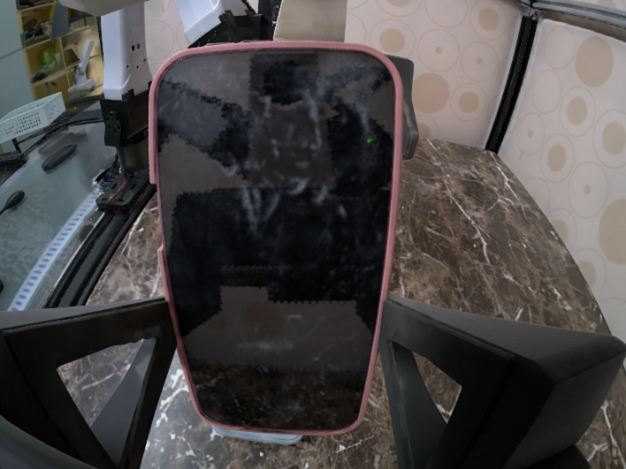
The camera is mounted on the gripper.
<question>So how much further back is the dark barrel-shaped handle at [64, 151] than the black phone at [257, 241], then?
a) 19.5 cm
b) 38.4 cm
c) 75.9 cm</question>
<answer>b</answer>
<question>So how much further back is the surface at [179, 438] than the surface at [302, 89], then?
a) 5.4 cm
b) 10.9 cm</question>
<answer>b</answer>
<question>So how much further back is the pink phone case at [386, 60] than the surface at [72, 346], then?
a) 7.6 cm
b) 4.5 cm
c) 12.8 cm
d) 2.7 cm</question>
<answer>d</answer>
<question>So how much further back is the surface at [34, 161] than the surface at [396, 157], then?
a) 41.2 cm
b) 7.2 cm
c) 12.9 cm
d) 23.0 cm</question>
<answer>a</answer>
